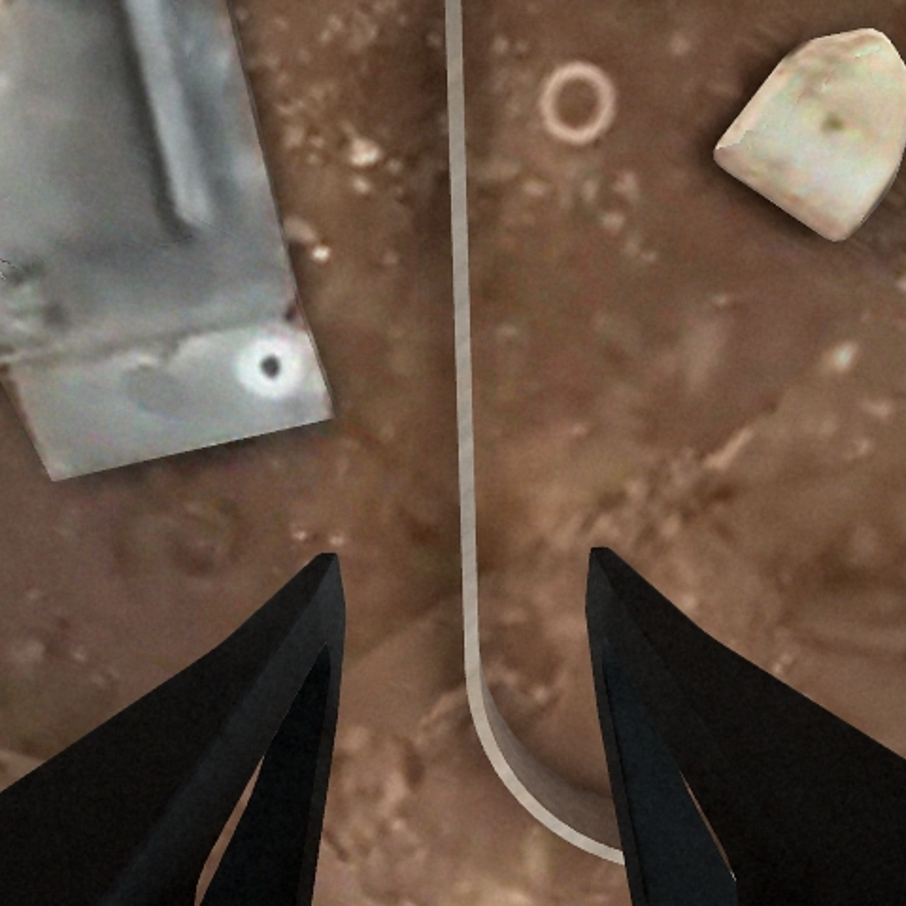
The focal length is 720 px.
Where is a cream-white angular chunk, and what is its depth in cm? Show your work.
Position in the image: (827, 167)
Edge pixels: (770, 75), (896, 173)
Size in the image = √((896 - 770)² + (173 - 75)²) = 160 px
Real size ≈ 3.3 cm
Distance from the camera = focal length · real size / size in the image = 720 · 3.3 / 160 = 14.8 cm
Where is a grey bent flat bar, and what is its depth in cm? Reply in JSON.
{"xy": [516, 765], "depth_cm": 16.4}
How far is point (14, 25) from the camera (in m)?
0.14
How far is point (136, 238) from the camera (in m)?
0.15
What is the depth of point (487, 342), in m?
0.17
